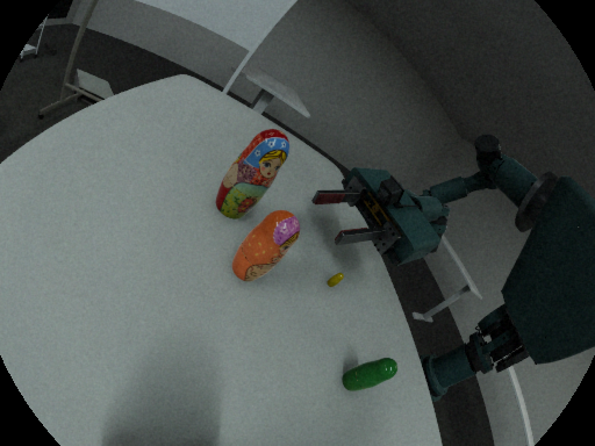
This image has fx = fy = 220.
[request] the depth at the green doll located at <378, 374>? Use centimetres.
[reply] 18.2 cm
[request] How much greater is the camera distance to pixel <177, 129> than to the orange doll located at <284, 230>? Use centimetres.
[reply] 14.9 cm
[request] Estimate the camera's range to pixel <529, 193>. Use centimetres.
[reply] 28.1 cm
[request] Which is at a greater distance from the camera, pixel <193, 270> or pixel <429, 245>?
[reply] pixel <429, 245>
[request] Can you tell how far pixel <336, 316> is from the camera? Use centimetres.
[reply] 28.6 cm
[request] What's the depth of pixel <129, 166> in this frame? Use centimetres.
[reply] 21.9 cm
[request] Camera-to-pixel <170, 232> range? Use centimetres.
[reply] 20.9 cm
